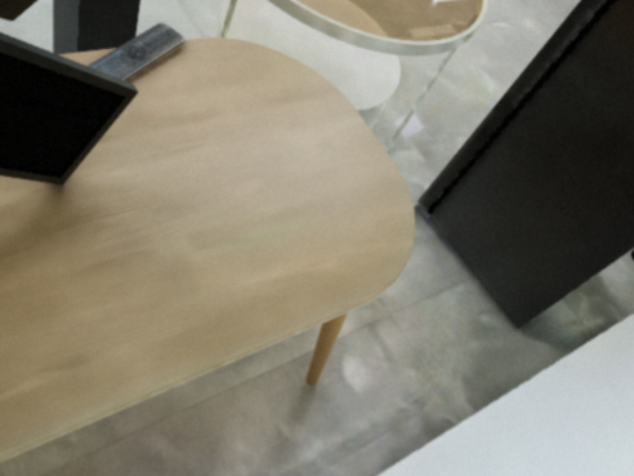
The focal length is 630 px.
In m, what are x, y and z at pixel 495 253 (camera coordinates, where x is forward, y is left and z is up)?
(1.448, -0.412, -0.037)

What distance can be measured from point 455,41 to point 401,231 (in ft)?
1.71

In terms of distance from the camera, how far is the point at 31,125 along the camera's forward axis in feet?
2.12

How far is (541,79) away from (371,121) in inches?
16.20

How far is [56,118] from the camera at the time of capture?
659mm

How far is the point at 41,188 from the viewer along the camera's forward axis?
737 mm

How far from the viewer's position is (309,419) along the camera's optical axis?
3.812ft

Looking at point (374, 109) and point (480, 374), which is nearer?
point (480, 374)

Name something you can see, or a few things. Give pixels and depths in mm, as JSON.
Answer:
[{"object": "remote control", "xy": [163, 41], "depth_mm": 935}]

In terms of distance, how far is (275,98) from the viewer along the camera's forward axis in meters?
0.97

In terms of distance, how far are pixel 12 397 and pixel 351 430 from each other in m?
0.72

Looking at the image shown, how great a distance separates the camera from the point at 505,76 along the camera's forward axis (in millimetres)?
2083

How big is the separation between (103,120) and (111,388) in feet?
0.98

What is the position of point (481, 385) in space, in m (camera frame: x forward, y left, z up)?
(1.345, -0.357, -0.320)

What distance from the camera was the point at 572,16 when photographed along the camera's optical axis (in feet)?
3.77

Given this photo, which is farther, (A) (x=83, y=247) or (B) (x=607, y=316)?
(B) (x=607, y=316)

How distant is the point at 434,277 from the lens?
1.48 meters

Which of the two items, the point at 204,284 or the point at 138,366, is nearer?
the point at 138,366
